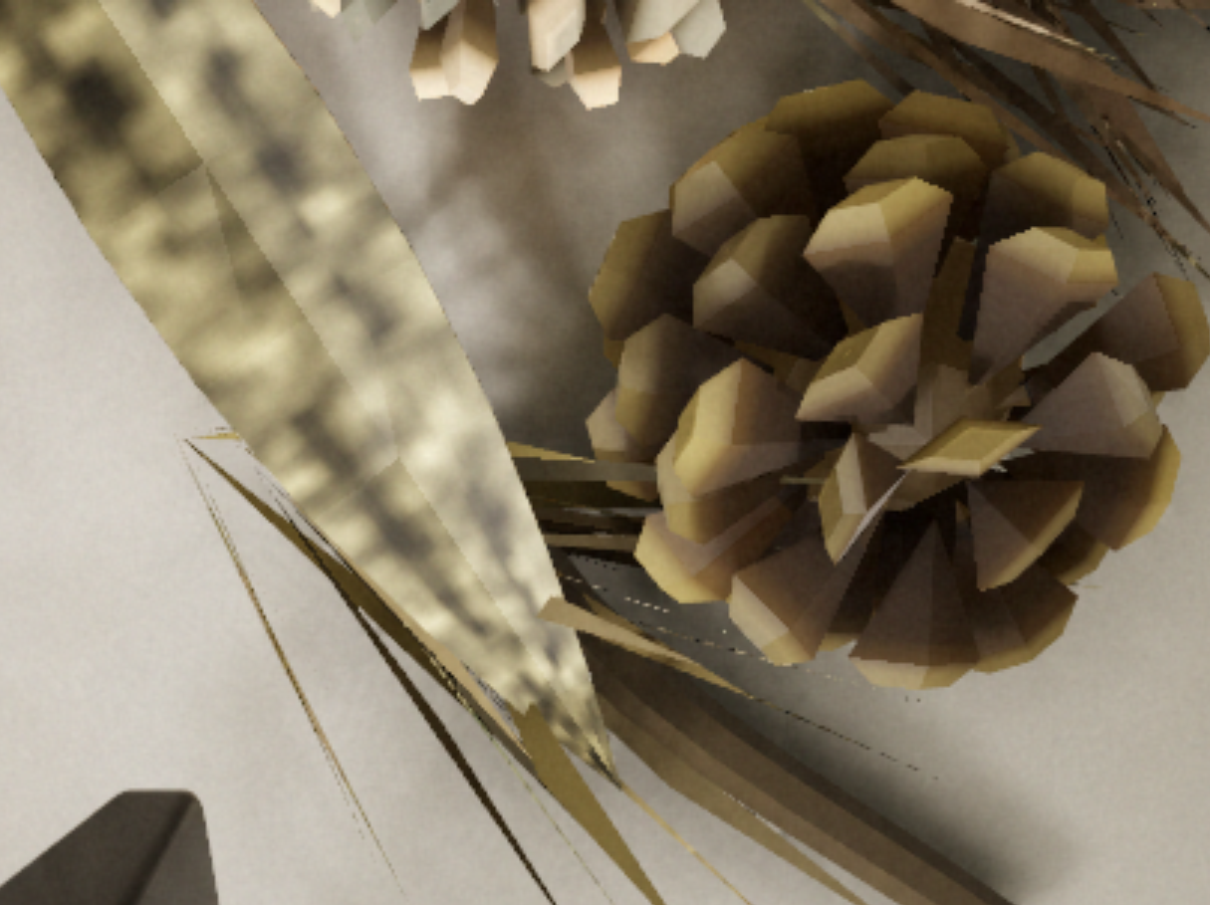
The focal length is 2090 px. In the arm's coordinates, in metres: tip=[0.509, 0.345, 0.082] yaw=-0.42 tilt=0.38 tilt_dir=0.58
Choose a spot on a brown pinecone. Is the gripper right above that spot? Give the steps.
Brown pinecone: pixel (885, 365)
Where the gripper would land: (561, 593)
Gap right in the image ≈ 0.019 m
Gap up in the image ≈ 0.024 m
Image right, in the arm's axes = (cos(yaw), sin(yaw)) = (cos(-0.42), sin(-0.42)) = (0.913, -0.408)
Image up, in the arm's axes = (-sin(yaw), cos(yaw)) = (0.408, 0.913)
Move = gap right × image right + gap up × image up = 0.019 × (0.913, -0.408) + 0.024 × (0.408, 0.913) = (0.027, 0.014) m
Goal = tip + move = (0.509, 0.345) + (0.027, 0.014) = (0.536, 0.359) m
Length of the move = √(0.027² + 0.014²) = 0.030 m
Lined up (within 0.02 m)? 0.030 ≥ 0.02, so no
